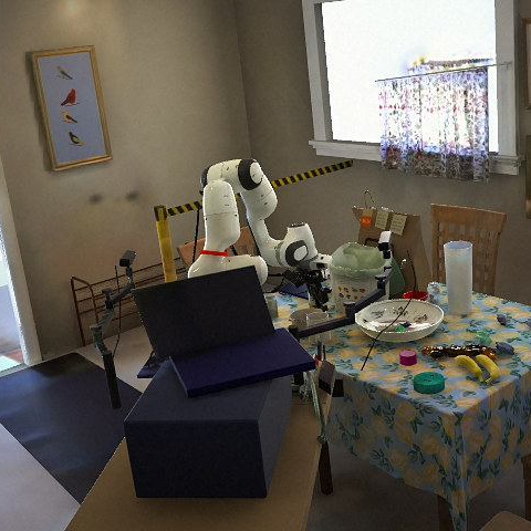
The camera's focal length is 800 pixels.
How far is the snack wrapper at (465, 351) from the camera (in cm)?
270.9
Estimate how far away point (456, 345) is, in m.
2.823
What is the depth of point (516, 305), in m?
3.155
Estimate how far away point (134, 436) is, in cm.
201.8
